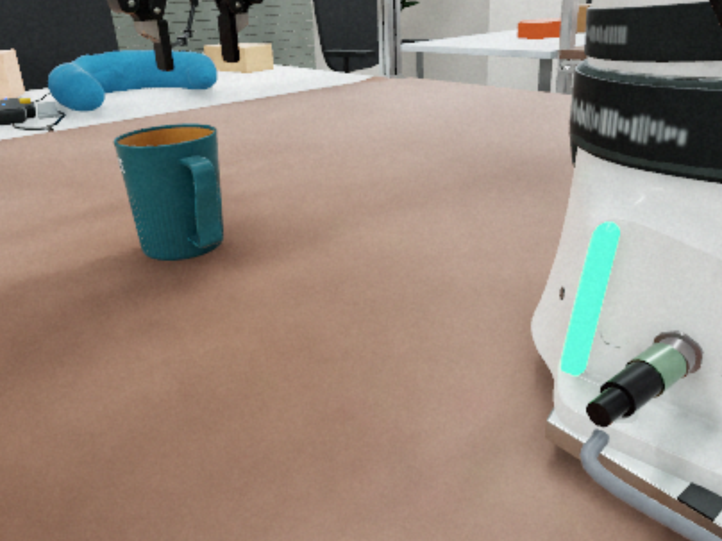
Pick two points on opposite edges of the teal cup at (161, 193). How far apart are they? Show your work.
Real span: about 7.2 cm
Opposite edges: (128, 197), (221, 187)
Span in the image = sqrt((221 - 128)^2 + (197 - 187)^2) = 94 px
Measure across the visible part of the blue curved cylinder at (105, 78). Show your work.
Real span: about 35.9 cm
Opposite edges: (48, 90), (210, 59)
Span in the image = sqrt((210 - 48)^2 + (90 - 59)^2) = 165 px
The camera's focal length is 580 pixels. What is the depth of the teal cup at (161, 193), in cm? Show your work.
Depth = focal length * real span / span in the image = 580 * 7.2 / 94 = 44.4 cm
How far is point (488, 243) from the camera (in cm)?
46.9
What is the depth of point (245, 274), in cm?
44.2
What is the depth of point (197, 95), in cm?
135.6
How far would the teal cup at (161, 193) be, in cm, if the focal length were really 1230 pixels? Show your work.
Depth = focal length * real span / span in the image = 1230 * 7.2 / 94 = 94.2 cm
